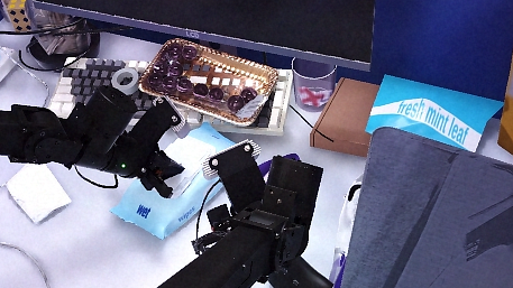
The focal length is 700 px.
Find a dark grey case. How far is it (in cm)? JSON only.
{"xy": [440, 216], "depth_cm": 98.1}
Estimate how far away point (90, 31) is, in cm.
129.6
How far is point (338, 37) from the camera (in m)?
1.079
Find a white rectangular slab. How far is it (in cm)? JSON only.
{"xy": [33, 187], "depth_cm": 117.6}
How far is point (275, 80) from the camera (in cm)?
122.9
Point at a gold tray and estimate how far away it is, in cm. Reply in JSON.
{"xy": [226, 102], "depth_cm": 124.2}
